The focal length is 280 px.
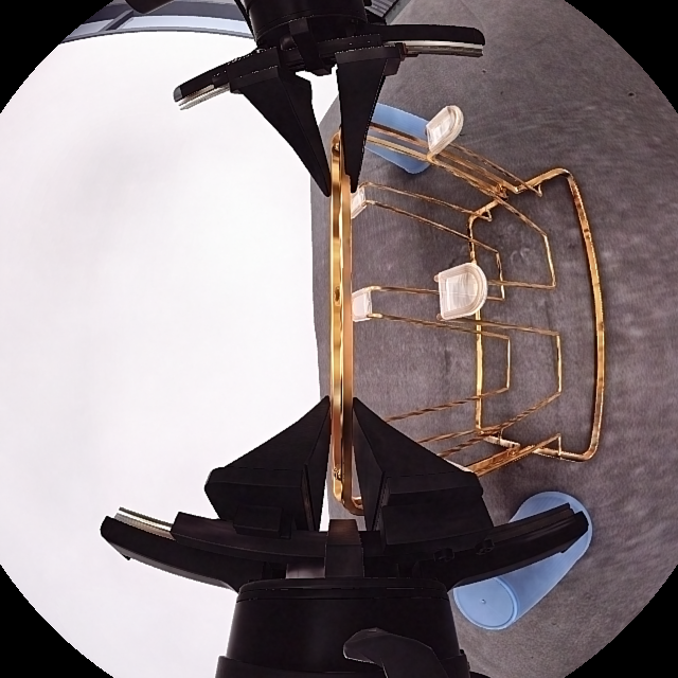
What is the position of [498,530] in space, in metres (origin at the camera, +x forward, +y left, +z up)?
(0.067, -0.053, -0.063)

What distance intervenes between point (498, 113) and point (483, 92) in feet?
0.147

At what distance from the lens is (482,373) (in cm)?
25.0

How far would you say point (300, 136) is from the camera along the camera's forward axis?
109 millimetres

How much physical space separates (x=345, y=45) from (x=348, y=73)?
2.0cm

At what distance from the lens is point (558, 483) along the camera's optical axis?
0.533ft

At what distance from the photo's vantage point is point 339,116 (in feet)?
1.746

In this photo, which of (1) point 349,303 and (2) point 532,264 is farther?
(2) point 532,264

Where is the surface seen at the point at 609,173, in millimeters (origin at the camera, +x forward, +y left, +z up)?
(116, -211, 129)

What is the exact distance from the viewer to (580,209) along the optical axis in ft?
0.458

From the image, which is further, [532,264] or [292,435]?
[532,264]

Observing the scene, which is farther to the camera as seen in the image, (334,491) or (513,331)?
(513,331)

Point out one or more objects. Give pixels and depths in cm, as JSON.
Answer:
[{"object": "gold wire cup rack", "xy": [466, 298], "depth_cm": 9.7}]

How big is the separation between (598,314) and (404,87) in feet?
1.463

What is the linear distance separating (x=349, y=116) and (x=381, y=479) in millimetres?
144

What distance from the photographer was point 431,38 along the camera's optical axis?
72 millimetres

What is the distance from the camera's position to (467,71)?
0.212 metres

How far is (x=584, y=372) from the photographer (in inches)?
6.18
